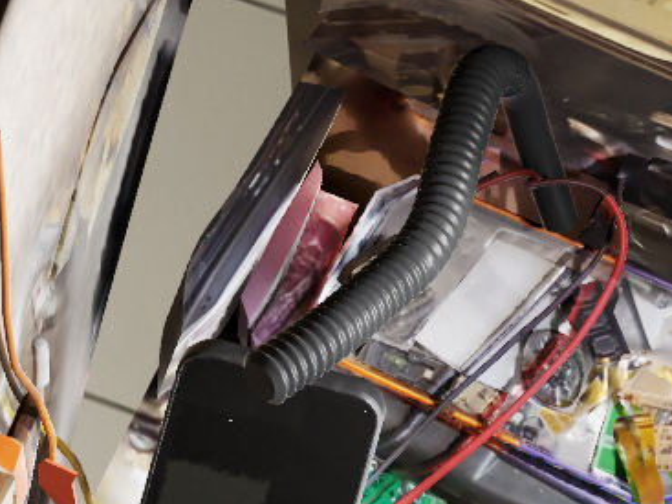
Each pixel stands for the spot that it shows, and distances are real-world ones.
Q1. Distance from the point at <11, 501> to the point at <30, 24>? Roughly is fine.
A1. 0.2 meters

Q2. Which object has the greater depth, the point at <513, 473> or the point at <30, 24>?
A2. the point at <513, 473>

Q3. For the point at <11, 501> and the point at <352, 88>, which is farther from the camera?
A3. the point at <352, 88>

Q4. How far is the point at <590, 13> from where the picture was taken? Roughly is fine.
A4. 1.3 meters

Q5. i need the depth for the point at <94, 74>
Roughly is fine.
A5. 1.4 meters

Q6. what depth is the point at <464, 123> at
Roughly is fine.
A6. 1.3 meters

